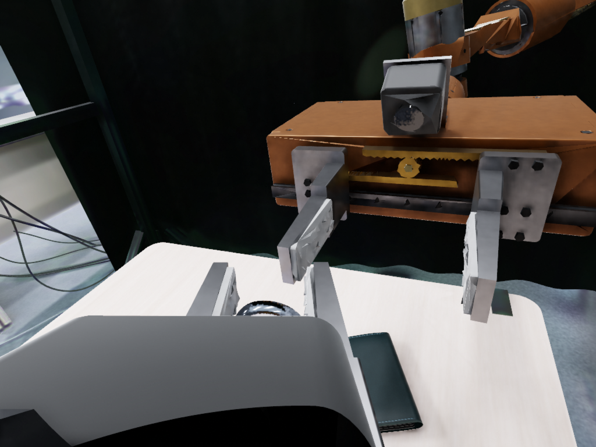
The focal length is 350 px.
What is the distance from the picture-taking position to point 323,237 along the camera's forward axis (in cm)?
14.2

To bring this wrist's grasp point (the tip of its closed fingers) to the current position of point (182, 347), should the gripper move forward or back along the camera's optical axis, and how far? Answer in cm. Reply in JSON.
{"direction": "back", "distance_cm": 8.5}

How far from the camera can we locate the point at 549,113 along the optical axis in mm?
170

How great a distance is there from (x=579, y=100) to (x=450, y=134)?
0.286 feet

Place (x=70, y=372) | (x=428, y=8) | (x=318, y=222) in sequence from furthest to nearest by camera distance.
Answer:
(x=428, y=8)
(x=318, y=222)
(x=70, y=372)

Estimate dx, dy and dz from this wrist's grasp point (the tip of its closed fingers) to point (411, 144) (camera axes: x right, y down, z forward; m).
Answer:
(0.062, -0.057, 0.056)

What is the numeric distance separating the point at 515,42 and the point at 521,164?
12.99 inches

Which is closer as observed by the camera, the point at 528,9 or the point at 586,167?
the point at 586,167

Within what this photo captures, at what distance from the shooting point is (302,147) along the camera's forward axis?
17.5 centimetres

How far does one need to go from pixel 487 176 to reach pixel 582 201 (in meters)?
0.048

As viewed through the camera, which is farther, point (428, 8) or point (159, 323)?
point (428, 8)

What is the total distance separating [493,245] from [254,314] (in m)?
0.075

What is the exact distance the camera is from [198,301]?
8.8 centimetres

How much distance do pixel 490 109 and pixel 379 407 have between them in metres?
0.253

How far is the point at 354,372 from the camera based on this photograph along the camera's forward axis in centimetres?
6.4

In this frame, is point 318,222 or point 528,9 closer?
point 318,222

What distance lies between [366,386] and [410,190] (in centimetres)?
13.0

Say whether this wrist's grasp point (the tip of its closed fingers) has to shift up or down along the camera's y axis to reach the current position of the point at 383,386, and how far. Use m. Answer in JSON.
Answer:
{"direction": "down", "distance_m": 0.131}

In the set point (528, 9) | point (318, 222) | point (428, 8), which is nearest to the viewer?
point (318, 222)

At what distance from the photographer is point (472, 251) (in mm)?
105

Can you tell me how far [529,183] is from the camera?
138 millimetres

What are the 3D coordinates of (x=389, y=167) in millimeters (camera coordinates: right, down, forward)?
(46, -28, 175)

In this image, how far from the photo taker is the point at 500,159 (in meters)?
0.138

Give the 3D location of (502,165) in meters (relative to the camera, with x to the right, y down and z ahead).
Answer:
(0.082, -0.023, 0.139)

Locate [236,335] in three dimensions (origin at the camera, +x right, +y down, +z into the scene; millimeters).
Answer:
(-4, 8, 24)

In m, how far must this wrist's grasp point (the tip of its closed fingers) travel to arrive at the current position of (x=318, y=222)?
0.038

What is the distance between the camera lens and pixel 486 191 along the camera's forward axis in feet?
0.415
